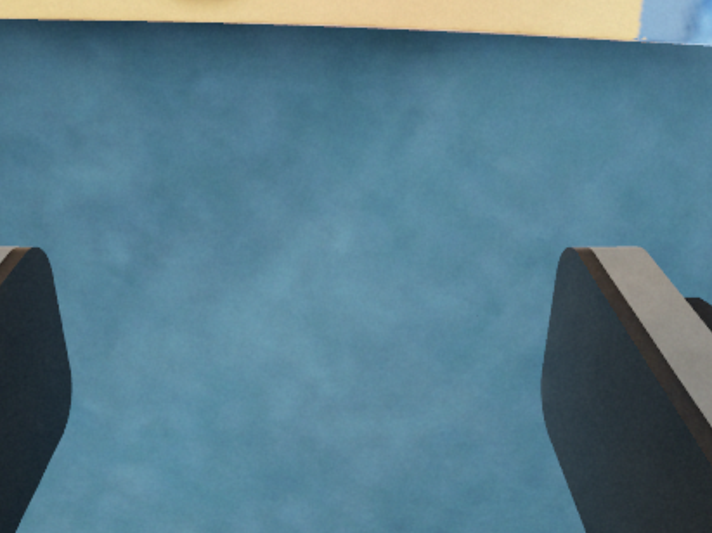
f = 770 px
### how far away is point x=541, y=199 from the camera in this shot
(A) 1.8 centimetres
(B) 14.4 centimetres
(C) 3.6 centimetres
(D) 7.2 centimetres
(B)

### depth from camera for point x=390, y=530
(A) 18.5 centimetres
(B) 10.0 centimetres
(A)

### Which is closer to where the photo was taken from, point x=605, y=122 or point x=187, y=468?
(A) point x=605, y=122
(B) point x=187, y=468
(A)

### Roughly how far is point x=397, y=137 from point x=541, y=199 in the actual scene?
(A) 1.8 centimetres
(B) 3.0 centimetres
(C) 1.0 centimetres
(B)

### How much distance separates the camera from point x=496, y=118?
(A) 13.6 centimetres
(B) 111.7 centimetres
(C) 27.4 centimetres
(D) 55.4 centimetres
(A)

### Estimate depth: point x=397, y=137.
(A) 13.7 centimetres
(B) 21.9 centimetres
(A)

